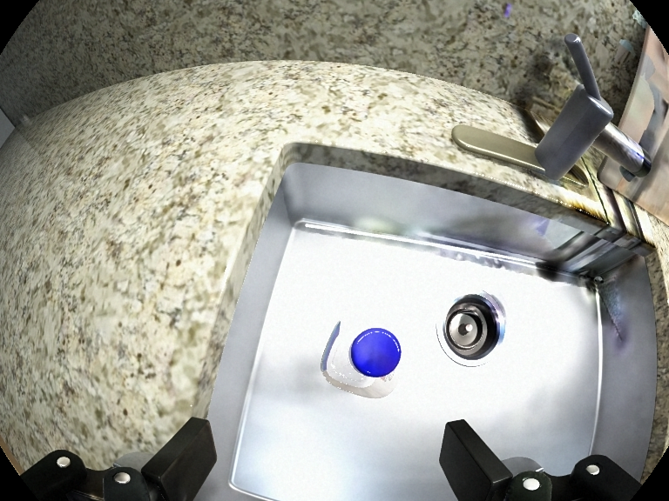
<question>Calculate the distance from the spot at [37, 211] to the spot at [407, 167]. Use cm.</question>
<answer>51.2 cm</answer>
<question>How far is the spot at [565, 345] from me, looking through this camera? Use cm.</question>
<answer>30.3 cm</answer>
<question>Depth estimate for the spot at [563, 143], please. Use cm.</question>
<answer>17.8 cm</answer>
